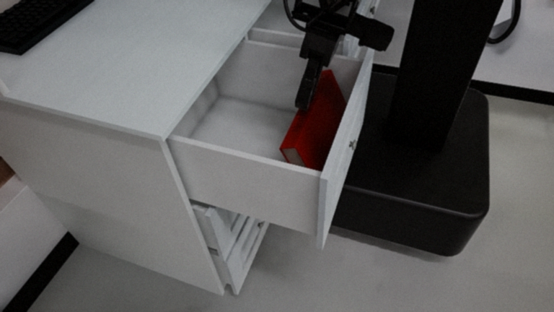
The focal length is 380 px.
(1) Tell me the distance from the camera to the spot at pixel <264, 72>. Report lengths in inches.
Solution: The depth is 38.0in.
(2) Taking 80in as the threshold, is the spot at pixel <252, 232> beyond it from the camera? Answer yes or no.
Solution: No
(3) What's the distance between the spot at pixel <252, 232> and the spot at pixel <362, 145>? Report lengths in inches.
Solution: Close to 17.3in.
